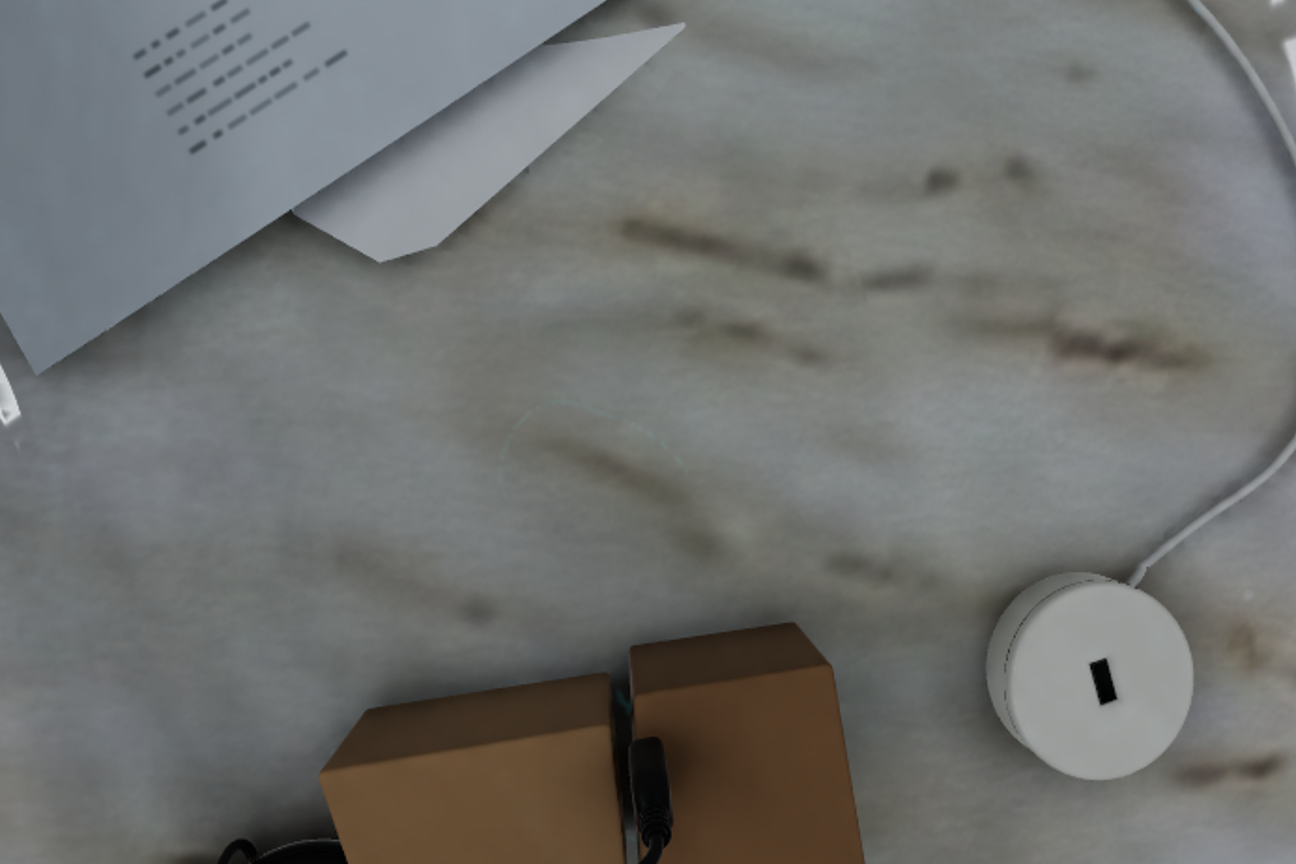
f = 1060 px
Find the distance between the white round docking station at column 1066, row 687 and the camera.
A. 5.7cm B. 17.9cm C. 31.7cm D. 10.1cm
C.
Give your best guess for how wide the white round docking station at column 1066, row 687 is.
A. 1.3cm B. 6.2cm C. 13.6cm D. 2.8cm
B.
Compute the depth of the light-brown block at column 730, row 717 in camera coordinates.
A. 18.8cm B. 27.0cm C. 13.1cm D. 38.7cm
B.
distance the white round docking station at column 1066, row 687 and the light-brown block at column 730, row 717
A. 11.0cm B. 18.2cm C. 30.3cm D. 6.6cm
A.
